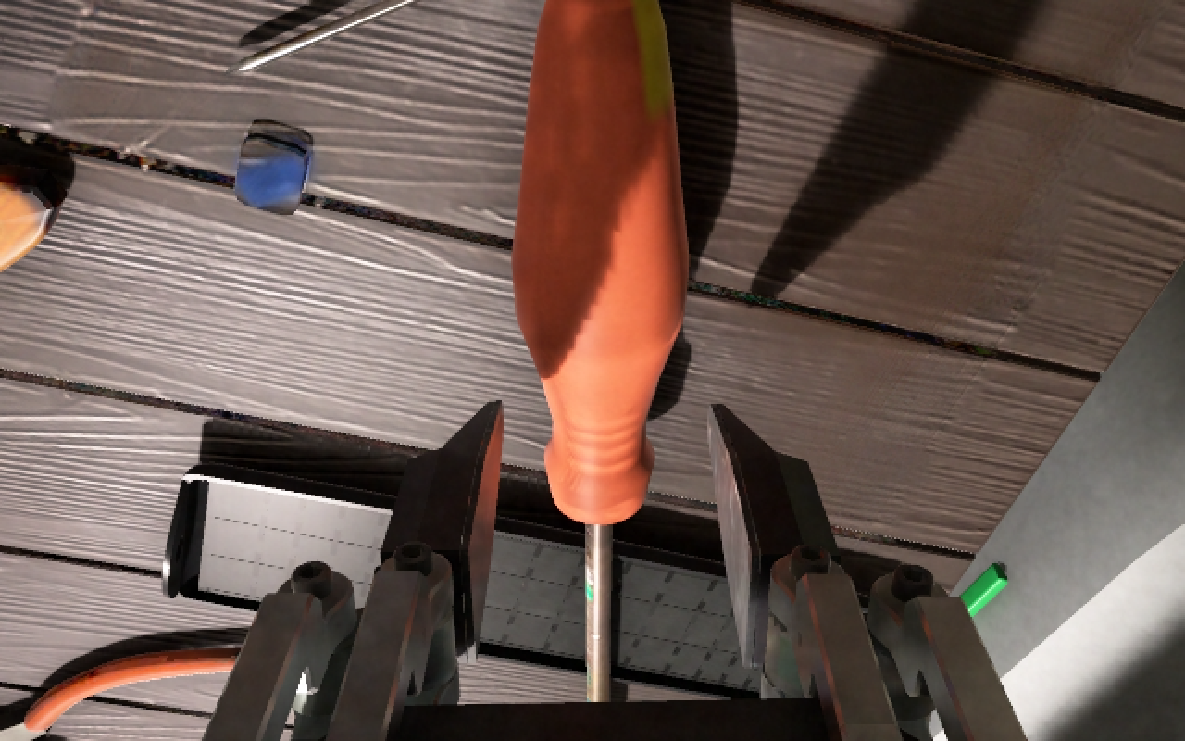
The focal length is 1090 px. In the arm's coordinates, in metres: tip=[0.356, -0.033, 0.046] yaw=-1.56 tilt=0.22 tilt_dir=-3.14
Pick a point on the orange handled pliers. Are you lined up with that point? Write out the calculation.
Orange handled pliers: pixel (36, 721)
Going straight down, the gripper lands at: (604, 377)
Error right in the picture ≈ -0.150 m
Error up in the picture ≈ -0.113 m
Picture right, in the arm's axes = (cos(yaw), sin(yaw)) = (cos(-1.56), sin(-1.56)) = (0.011, -1.000)
Picture up, in the arm's axes = (-sin(yaw), cos(yaw)) = (1.000, 0.011)
Move = error right × picture right + error up × picture up = -0.150 × (0.011, -1.000) + (-0.113) × (1.000, 0.011) = (-0.115, 0.149) m
New position = tip + move = (0.356, -0.033) + (-0.115, 0.149) = (0.241, 0.116) m
Length of the move = √((-0.115)² + 0.149²) = 0.188 m
Lined up (within 0.02 m)? 0.188 ≥ 0.02, so no
